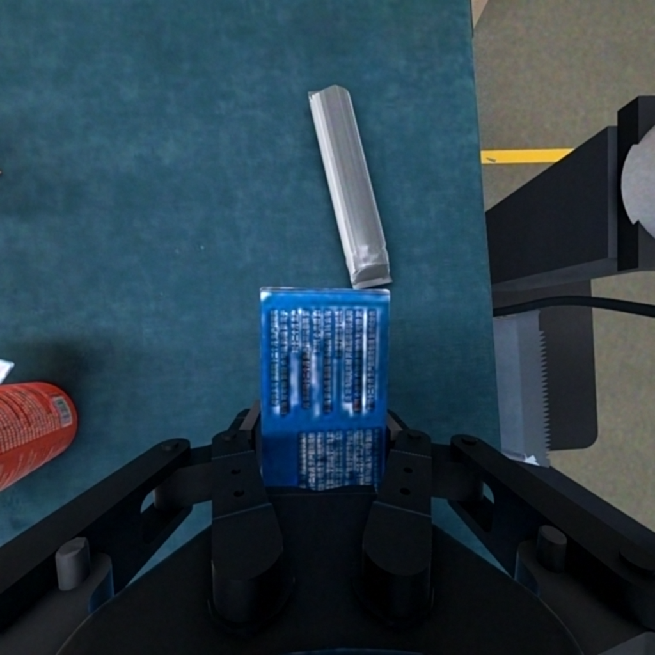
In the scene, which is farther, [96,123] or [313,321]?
[96,123]

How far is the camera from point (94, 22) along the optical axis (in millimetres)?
296

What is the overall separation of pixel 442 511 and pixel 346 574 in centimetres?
31.9

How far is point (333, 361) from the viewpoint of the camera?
108 millimetres

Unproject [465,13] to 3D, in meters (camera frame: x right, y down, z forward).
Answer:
(0.145, -0.330, 0.296)

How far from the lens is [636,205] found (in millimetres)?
278

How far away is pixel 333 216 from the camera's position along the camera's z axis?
300 millimetres

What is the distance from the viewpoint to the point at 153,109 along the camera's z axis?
298 mm

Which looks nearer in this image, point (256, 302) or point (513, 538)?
point (513, 538)

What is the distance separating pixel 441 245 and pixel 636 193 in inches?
7.42

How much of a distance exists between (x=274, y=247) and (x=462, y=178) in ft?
0.699

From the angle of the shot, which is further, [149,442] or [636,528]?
[636,528]

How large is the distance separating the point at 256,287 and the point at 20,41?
0.358m

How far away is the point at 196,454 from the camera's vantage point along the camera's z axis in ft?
0.330

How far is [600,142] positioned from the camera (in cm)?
30.8

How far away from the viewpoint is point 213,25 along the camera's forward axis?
29.6 centimetres

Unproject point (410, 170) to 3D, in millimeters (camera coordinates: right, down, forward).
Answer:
(88, -167, 299)

